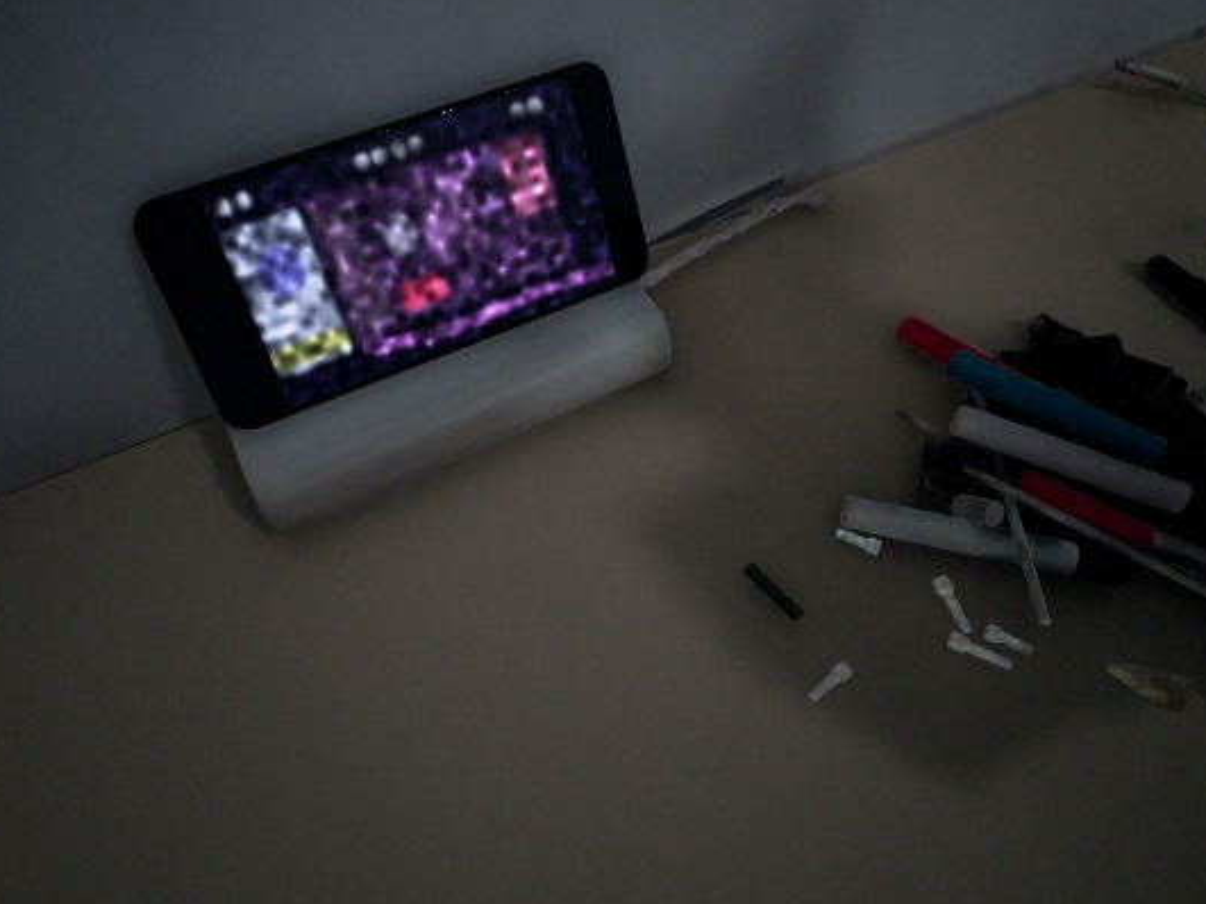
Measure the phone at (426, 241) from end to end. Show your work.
True span ≈ 15.3 cm
Endpoints: (175, 322), (631, 176)
Span in the image = sqrt((631 - 175)^2 + (322 - 176)^2) = 479 px
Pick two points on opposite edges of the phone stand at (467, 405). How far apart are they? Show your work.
True span ≈ 14.7 cm
Endpoints: (245, 481), (669, 337)
Span in the image = sqrt((669 - 245)^2 + (481 - 337)^2) = 448 px
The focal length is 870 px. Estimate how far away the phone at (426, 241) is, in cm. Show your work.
Depth = focal length * true span / span in the image = 870 * 15.3 / 479 = 27.8 cm
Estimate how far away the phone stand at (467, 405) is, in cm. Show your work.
Depth = focal length * true span / span in the image = 870 * 14.7 / 448 = 28.5 cm
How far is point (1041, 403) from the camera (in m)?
0.28
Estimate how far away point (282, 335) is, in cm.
26.9
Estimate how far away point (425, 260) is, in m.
0.28
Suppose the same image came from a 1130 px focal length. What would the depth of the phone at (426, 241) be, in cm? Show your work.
Depth = focal length * true span / span in the image = 1130 * 15.3 / 479 = 36.1 cm
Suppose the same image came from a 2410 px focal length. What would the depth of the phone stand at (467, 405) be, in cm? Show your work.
Depth = focal length * true span / span in the image = 2410 * 14.7 / 448 = 79.1 cm
